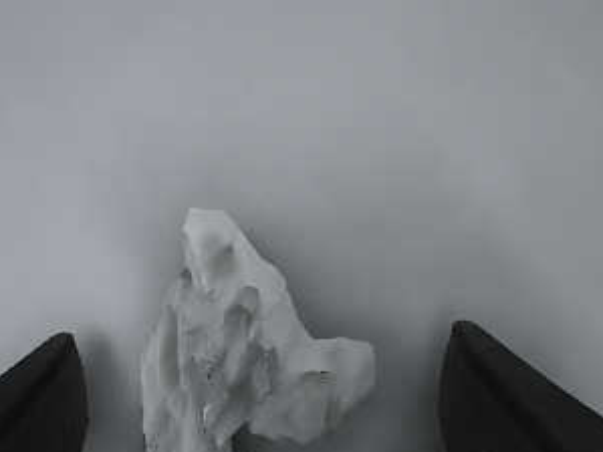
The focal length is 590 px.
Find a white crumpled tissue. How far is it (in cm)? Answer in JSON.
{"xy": [222, 317], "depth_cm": 10.6}
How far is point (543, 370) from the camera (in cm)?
13.1
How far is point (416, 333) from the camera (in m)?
0.132
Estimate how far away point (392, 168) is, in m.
0.142
